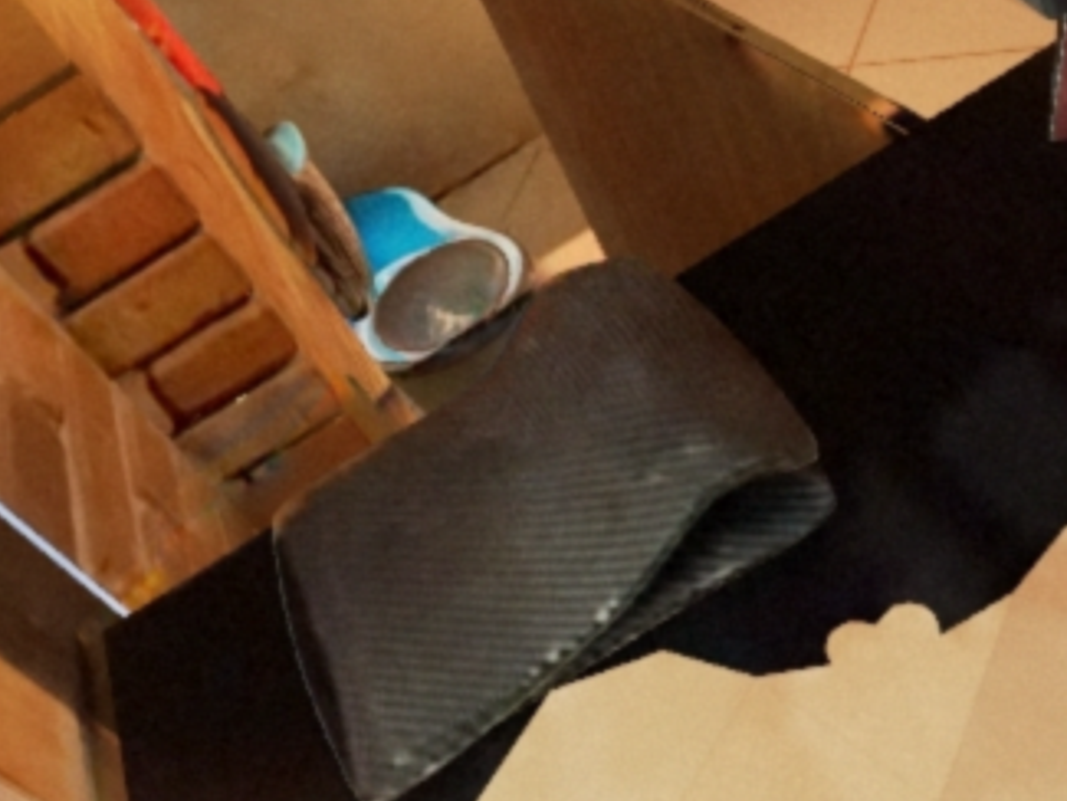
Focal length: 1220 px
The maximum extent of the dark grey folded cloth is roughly 23.2 cm.
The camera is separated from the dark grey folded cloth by 50.8 cm.
